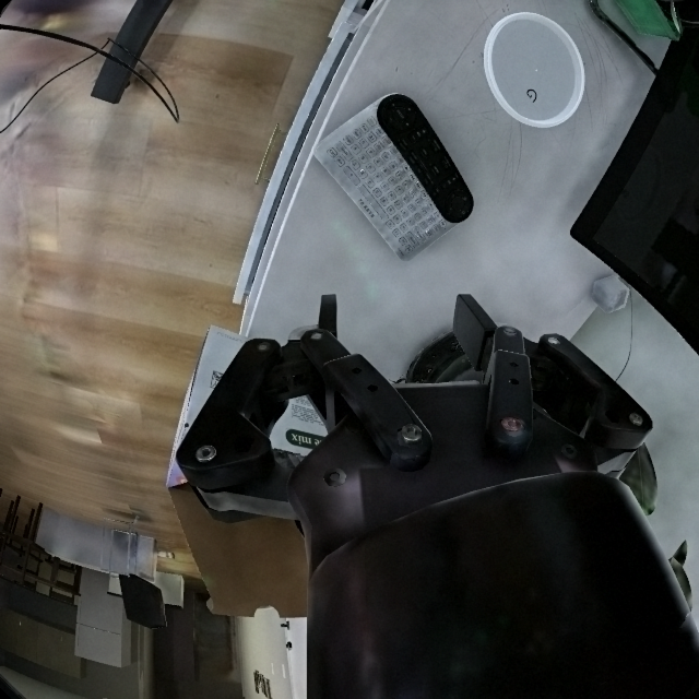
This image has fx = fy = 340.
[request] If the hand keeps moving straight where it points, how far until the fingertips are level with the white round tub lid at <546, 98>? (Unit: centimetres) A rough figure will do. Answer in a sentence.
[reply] The fingertips would come level with the white round tub lid after a forward move of 16 centimeters.
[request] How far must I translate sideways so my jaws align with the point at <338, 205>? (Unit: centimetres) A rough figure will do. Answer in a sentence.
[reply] For the fingers to line up with the point at <338, 205>, the hand should shift 3 centimeters to the left.
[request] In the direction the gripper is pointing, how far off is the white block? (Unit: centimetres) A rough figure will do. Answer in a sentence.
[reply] In the pointing direction, the distance still to close between the jaws and the white block is 18 centimeters.
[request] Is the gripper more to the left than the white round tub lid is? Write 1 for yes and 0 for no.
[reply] 1
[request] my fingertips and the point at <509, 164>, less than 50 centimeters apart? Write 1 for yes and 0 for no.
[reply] 1
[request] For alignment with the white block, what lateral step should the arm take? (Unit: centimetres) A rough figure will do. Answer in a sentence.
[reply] Taken left-right from the claw, the white block is located 34 centimeters to the right.
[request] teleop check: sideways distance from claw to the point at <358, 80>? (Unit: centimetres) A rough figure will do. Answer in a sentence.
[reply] The off-center distance of the point at <358, 80> from the gripper centerline is 1 centimeter to the left.
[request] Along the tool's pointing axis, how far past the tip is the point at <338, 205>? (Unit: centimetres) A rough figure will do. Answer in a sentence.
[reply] Ignoring sideways offset, the point at <338, 205> is ahead of the fingertips along the gripper's pointing direction by 16 centimeters.
